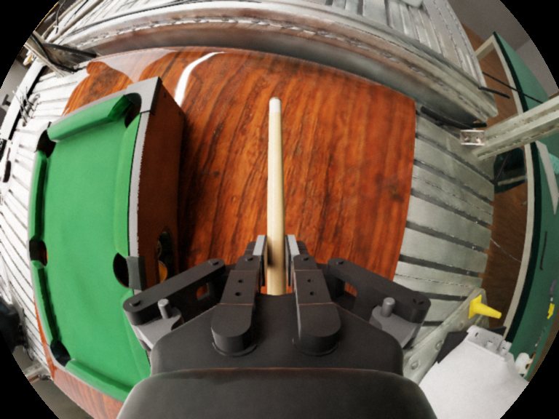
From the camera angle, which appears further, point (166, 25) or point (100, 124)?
point (166, 25)

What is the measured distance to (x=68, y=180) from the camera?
15.1cm

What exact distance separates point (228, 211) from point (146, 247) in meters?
0.090

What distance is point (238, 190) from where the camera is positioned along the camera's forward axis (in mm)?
212

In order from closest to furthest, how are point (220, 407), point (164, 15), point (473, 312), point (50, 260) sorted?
point (220, 407)
point (50, 260)
point (164, 15)
point (473, 312)

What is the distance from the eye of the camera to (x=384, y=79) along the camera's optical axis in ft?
0.775

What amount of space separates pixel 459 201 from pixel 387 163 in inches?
5.35

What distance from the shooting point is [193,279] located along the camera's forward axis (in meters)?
0.088

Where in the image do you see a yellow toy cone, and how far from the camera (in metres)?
(480, 308), 0.173 metres

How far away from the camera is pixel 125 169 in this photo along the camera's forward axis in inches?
5.40

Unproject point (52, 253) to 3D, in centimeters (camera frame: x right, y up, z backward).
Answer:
(-27.6, -5.4, -14.3)

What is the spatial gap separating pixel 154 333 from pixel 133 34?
0.397 metres

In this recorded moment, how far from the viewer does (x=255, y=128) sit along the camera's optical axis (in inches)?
8.58

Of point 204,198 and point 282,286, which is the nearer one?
point 282,286

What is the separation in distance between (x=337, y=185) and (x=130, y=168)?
0.197 m

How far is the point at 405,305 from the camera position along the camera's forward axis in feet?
0.218

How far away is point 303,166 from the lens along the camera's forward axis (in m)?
0.216

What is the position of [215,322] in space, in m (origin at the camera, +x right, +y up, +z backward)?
(-0.019, -0.033, -0.054)
